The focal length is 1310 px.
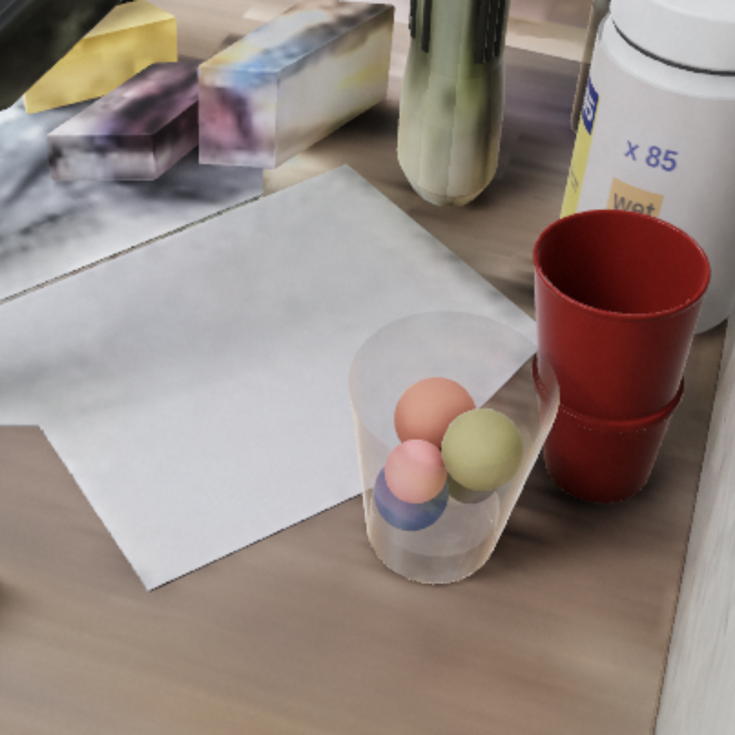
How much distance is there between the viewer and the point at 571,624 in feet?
2.018

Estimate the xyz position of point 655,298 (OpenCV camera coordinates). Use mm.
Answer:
(141, -34, 649)

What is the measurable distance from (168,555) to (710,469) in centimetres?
26.5

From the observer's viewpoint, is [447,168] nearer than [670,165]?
No

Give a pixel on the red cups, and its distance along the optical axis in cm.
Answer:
(619, 376), 60.1 cm

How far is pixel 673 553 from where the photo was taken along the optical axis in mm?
651

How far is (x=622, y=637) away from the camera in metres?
0.612

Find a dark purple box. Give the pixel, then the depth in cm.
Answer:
[159,130], 82.7 cm

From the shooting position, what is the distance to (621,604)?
62.6cm

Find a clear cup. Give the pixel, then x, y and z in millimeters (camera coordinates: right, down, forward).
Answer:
(453, 524), at (37, 68, 582)

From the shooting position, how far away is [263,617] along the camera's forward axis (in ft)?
1.984

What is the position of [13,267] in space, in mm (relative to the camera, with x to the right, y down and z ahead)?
(-212, -60, 772)

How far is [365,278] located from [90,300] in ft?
0.538

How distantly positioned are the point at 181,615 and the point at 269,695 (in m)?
0.058

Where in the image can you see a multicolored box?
(248,106)

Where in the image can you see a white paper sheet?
(183, 447)

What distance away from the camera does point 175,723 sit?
0.562 m

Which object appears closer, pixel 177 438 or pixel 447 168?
pixel 177 438

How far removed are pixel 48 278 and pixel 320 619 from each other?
0.286 metres

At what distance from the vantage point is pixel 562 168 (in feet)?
2.919

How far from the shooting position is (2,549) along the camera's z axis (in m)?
0.621

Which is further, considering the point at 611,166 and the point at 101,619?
the point at 611,166
